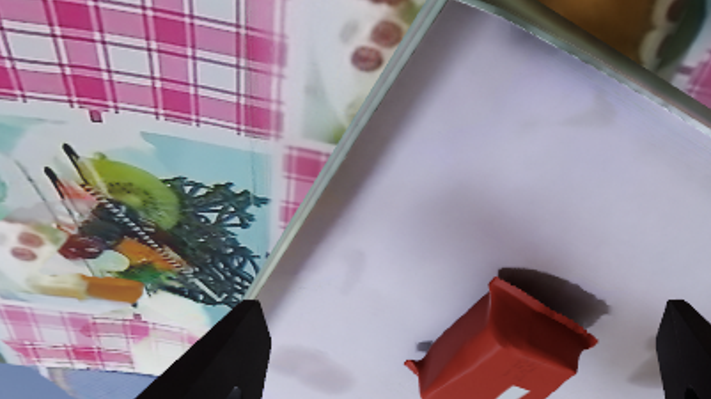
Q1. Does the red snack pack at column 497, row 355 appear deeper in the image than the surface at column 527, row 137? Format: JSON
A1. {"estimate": true}

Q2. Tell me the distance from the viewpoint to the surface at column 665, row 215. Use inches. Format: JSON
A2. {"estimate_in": 7.6}

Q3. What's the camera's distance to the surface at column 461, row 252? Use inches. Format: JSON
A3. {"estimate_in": 8.9}

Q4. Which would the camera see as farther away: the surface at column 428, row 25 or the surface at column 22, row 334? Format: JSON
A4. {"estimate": "surface at column 22, row 334"}

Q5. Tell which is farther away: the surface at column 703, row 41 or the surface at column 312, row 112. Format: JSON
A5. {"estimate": "surface at column 312, row 112"}

